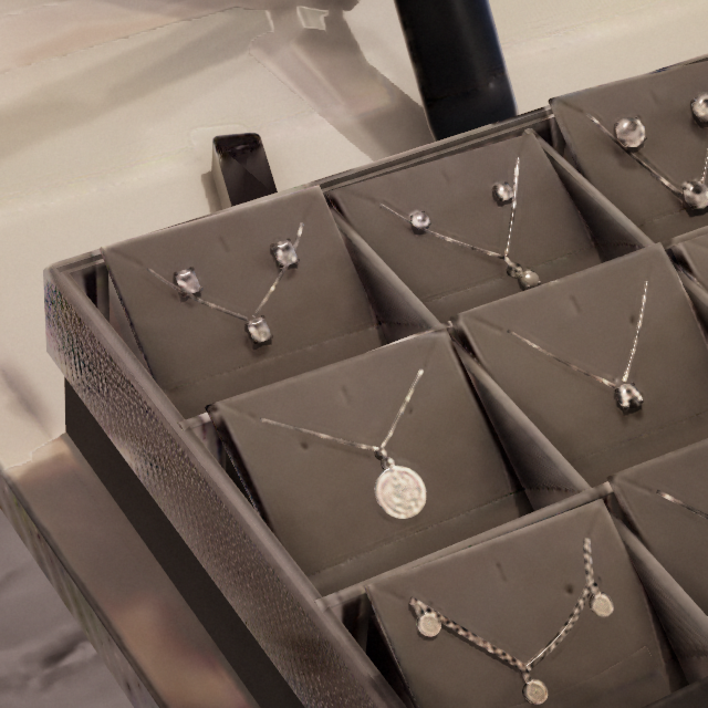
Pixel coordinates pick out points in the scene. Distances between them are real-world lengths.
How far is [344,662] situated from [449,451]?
0.08 m

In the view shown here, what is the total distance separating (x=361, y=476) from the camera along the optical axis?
0.55 meters

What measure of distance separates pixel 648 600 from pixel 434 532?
0.180 feet

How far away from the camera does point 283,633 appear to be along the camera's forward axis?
52.9cm

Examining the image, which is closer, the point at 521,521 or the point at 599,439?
the point at 521,521

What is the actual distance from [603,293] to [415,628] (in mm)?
125

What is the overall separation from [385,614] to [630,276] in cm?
13.6

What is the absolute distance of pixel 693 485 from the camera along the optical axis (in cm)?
54.7

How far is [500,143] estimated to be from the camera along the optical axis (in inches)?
25.21

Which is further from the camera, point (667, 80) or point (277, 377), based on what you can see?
point (667, 80)

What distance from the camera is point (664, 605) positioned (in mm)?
530

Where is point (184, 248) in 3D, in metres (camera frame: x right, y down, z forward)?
(-0.043, -0.027, 0.595)

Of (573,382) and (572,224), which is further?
(572,224)

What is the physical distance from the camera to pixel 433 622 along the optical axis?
0.51 m

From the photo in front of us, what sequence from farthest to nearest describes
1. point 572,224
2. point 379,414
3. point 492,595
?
point 572,224, point 379,414, point 492,595

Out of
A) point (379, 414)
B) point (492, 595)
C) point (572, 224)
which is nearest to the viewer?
point (492, 595)

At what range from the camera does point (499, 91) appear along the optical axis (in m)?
0.72

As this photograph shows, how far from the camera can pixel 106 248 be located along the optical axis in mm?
588

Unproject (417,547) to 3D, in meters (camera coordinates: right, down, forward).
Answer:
(0.015, 0.046, 0.552)

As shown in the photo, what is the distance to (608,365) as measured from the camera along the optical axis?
59.0cm

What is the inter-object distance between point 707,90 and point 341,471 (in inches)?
7.32

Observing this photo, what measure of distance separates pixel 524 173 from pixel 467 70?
0.288ft

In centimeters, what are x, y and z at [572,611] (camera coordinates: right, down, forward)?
(4.9, 5.8, 52.5)
